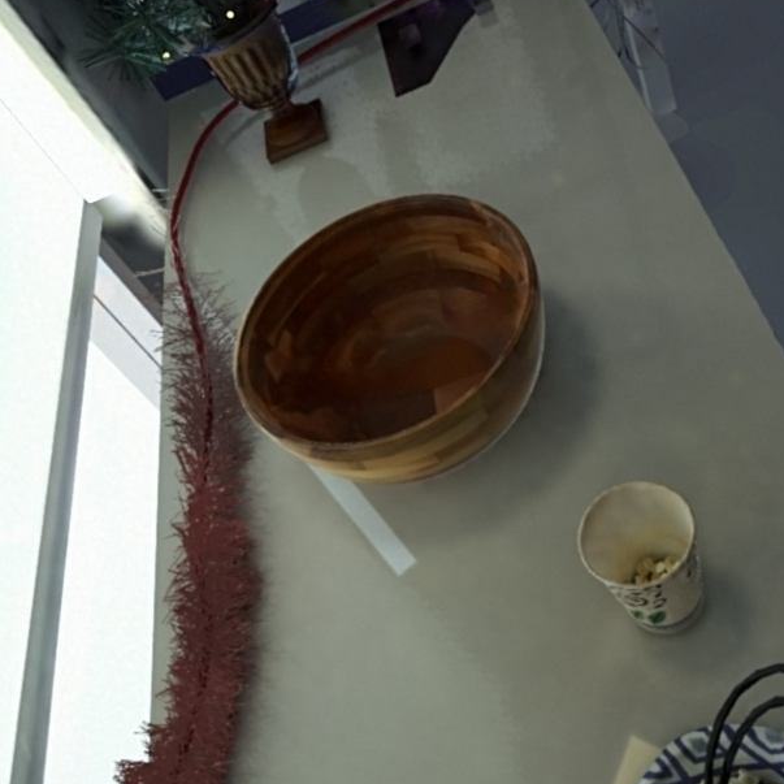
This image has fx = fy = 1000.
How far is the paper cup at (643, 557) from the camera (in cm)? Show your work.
Physical size ~ 8.1 cm
Edge pixels: (585, 564), (696, 552)
Size in the image = sqrt((696 - 585)**2 + (564 - 552)**2) = 112 px
Depth = focal length * physical size / size in the image = 1000 * 8.1 / 112 = 72.3 cm
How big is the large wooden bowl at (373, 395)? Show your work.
Physical size ~ 29.4 cm
Edge pixels: (290, 450), (516, 225)
Size in the image = sqrt((516 - 290)**2 + (450 - 225)**2) = 319 px
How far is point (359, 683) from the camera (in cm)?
85.6
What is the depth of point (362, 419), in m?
1.022
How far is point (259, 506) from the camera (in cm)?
102.1
